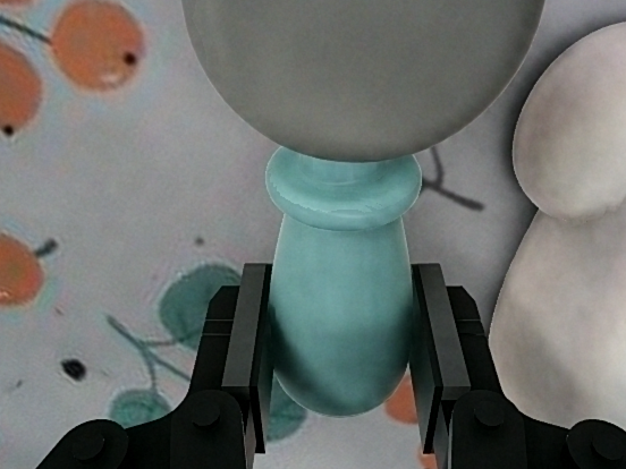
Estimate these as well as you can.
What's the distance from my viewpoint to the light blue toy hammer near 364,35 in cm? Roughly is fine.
5 centimeters.
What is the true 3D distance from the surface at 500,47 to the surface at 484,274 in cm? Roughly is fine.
13 centimeters.
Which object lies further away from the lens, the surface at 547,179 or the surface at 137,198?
The surface at 137,198.
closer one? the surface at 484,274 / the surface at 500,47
The surface at 500,47.
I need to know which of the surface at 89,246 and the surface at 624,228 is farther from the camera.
The surface at 89,246.
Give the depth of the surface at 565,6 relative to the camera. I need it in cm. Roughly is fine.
14 centimeters.
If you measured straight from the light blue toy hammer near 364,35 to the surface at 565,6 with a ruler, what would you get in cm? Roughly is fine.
11 centimeters.
